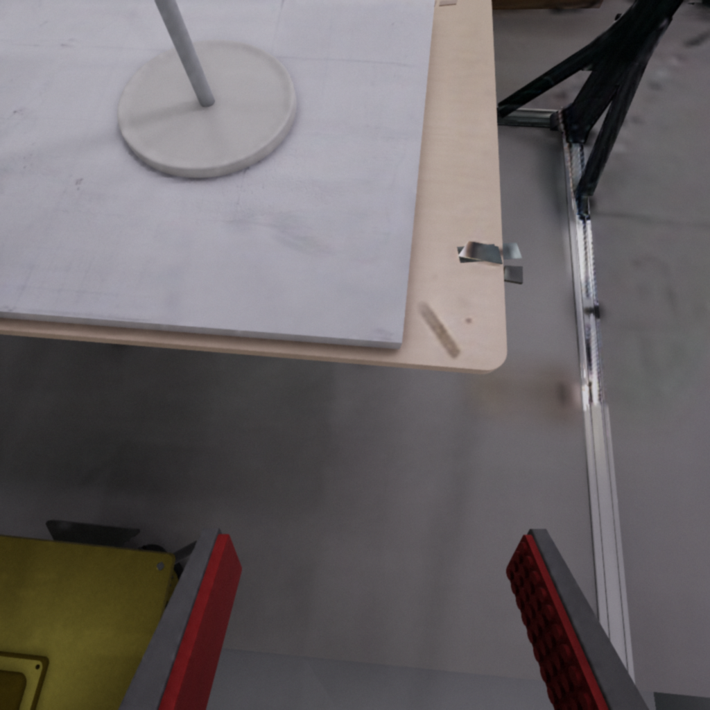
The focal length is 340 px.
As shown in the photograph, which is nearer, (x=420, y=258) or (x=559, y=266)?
(x=420, y=258)

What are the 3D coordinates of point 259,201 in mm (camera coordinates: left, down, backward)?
(105, -169, -371)

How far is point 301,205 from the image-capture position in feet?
1.211

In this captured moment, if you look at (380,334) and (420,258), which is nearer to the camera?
(380,334)

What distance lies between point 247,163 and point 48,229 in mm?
224

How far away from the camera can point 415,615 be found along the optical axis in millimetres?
791

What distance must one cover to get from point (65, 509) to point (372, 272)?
1031 millimetres

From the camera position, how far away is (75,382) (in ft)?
3.124

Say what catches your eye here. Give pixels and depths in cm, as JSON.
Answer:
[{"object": "white stand", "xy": [249, 116], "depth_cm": 39.3}]

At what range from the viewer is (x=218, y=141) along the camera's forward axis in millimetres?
383

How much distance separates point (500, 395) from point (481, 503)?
11.47 inches

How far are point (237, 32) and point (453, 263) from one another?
0.432m

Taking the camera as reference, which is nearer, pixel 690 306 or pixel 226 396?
pixel 226 396

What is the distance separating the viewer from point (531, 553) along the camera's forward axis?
9.3 centimetres

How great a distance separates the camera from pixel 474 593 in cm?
80.4

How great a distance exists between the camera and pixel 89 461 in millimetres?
891

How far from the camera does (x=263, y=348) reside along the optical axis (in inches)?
13.51

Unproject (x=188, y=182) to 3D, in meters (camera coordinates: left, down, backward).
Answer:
(0.188, -0.195, -0.378)
